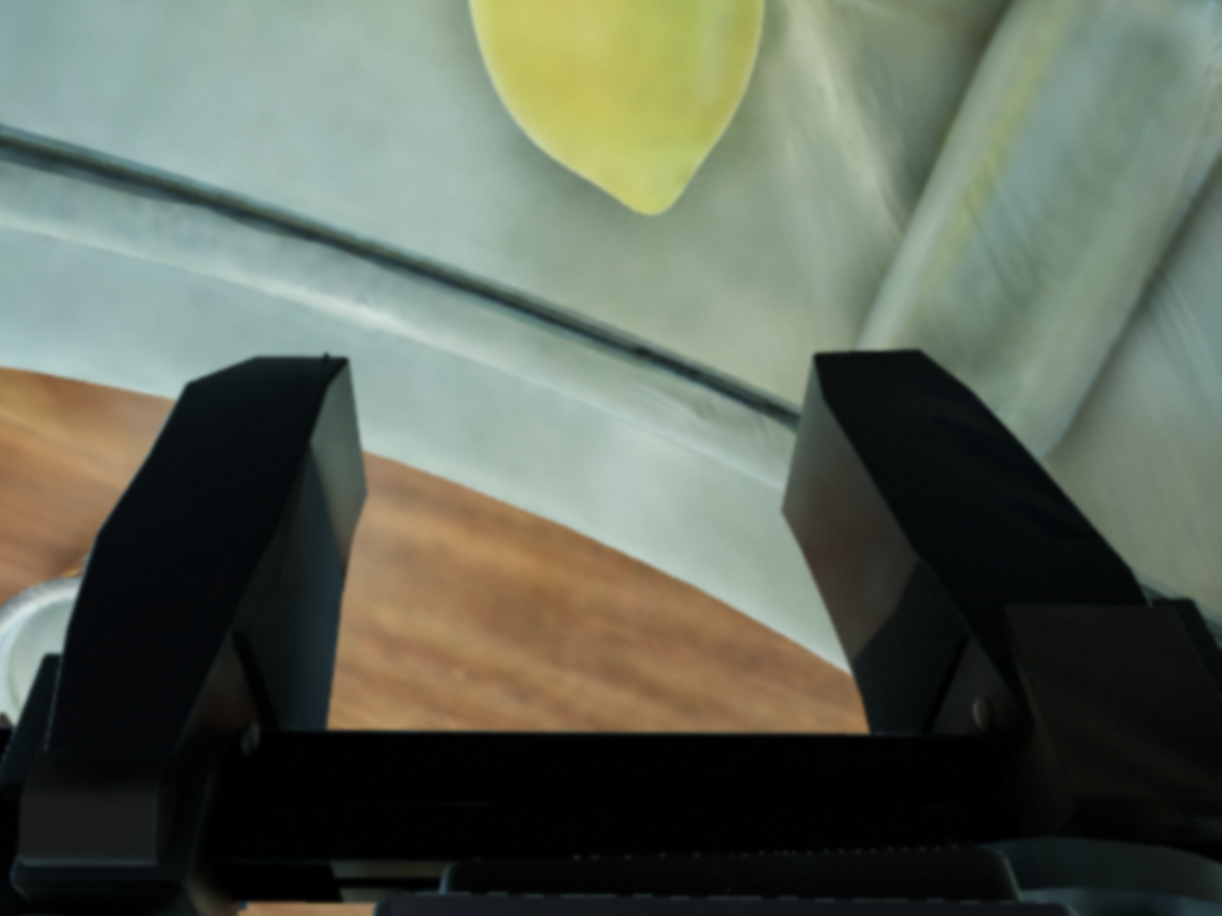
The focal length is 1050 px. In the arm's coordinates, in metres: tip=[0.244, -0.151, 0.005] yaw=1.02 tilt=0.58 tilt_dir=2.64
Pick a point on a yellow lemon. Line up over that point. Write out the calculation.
Yellow lemon: pixel (630, 3)
Spot straight below the gripper: (572, 314)
Gap right in the image ≈ 0.006 m
Gap up in the image ≈ 0.046 m
Image right, in the arm's axes = (cos(yaw), sin(yaw)) = (cos(1.02), sin(1.02)) = (0.523, 0.852)
Image up, in the arm's axes = (-sin(yaw), cos(yaw)) = (-0.852, 0.523)
Move = gap right × image right + gap up × image up = 0.006 × (0.523, 0.852) + 0.046 × (-0.852, 0.523) = (-0.036, 0.029) m
New position = tip + move = (0.244, -0.151) + (-0.036, 0.029) = (0.208, -0.122) m
Length of the move = √((-0.036)² + 0.029²) = 0.046 m
Already lined up (within 0.02 m)? 0.046 ≥ 0.02, so no
